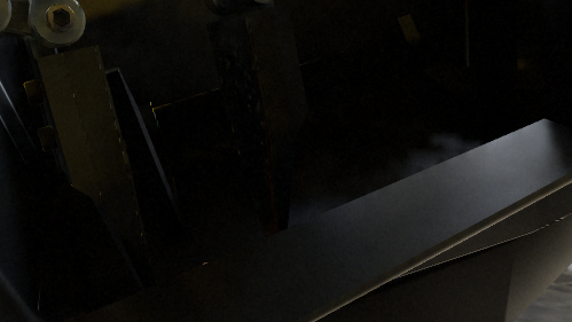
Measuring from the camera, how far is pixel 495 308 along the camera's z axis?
0.141 meters

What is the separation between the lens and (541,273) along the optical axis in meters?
0.149

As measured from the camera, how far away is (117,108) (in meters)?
0.141

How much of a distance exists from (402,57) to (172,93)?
108mm

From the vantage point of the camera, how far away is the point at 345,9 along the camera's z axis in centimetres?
25.1

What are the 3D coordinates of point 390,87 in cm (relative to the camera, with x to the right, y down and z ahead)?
(4.8, -3.6, 25.4)

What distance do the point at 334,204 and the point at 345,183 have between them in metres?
0.013

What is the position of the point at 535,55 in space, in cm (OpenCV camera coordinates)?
(12.0, -5.3, 26.9)

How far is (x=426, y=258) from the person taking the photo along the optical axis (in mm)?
85

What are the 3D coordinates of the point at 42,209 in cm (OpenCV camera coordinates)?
(-10.2, 2.0, 20.1)

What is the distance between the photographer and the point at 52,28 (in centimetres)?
8.5

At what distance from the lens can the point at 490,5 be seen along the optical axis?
166 millimetres

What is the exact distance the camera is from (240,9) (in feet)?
0.409

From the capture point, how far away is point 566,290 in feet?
0.615

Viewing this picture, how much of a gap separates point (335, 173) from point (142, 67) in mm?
111

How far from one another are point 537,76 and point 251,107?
0.169 meters
